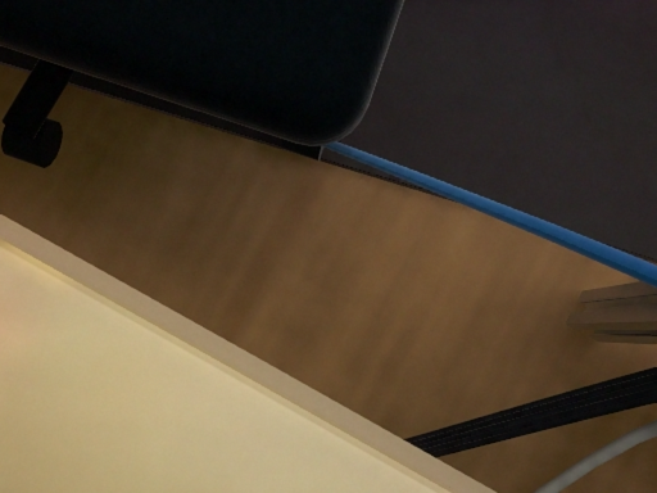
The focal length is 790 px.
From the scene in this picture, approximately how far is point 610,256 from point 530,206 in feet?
1.914

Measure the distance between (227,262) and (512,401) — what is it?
32.3 cm

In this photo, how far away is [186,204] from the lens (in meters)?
0.823

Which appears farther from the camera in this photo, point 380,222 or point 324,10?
point 380,222

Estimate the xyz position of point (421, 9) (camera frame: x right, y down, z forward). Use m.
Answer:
(0.098, -0.248, 0.825)

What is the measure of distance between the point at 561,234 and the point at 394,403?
1.861 feet

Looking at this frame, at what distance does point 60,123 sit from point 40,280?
2.603 ft

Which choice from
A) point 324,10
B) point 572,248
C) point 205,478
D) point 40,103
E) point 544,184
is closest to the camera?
point 205,478

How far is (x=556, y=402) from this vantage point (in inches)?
24.32

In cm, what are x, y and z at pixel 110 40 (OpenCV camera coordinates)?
(-10.6, -10.0, 38.2)

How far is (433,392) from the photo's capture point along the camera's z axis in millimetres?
799

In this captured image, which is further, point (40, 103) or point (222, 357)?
point (40, 103)

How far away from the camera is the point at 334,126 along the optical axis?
1.278 ft

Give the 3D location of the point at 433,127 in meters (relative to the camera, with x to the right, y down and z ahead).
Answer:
(0.108, -0.122, 0.812)

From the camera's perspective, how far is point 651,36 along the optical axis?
0.820 m

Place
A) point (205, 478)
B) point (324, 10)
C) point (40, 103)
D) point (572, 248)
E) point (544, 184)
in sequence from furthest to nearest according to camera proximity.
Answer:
point (544, 184) → point (40, 103) → point (324, 10) → point (572, 248) → point (205, 478)

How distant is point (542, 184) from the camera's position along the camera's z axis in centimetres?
80.4

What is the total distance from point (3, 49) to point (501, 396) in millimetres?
629

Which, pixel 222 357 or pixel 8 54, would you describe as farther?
pixel 8 54

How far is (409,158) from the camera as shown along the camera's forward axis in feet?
2.654

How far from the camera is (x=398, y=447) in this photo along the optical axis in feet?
0.342

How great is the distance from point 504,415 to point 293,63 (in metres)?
0.395

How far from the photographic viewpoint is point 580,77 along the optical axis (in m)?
0.816
